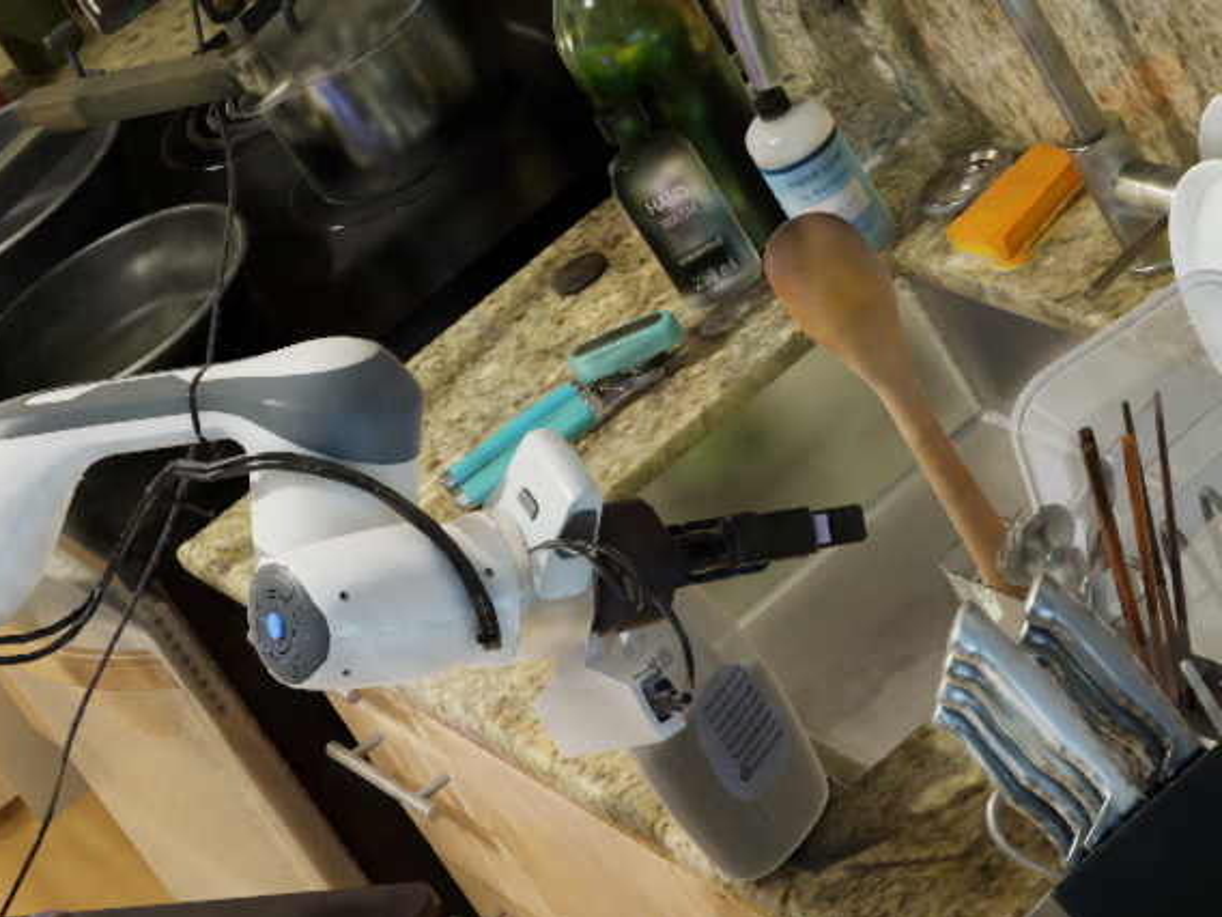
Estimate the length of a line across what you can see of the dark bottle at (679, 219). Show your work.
Physical size ≈ 6.7 cm
Edge pixels: (645, 241), (722, 193)
Apparent size = √((722 − 645)² + (241 − 193)²) = 91 px
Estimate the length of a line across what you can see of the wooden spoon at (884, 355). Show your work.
Physical size ≈ 22.2 cm
Edge pixels: (787, 219), (1004, 523)
Apparent size = √((1004 − 787)² + (523 − 219)²) = 374 px
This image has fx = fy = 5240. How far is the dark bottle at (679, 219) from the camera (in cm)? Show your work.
Depth = focal length × physical size ÷ apparent size = 5240 × 6.7 ÷ 91 = 385.8 cm
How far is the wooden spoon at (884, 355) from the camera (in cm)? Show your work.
Depth = focal length × physical size ÷ apparent size = 5240 × 22.2 ÷ 374 = 311.0 cm
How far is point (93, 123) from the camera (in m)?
3.706
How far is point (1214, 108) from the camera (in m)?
3.108
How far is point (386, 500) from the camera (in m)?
2.897
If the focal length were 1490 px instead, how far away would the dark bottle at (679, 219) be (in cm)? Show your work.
Depth = focal length × physical size ÷ apparent size = 1490 × 6.7 ÷ 91 = 109.7 cm
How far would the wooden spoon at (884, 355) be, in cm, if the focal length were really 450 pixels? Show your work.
Depth = focal length × physical size ÷ apparent size = 450 × 22.2 ÷ 374 = 26.7 cm
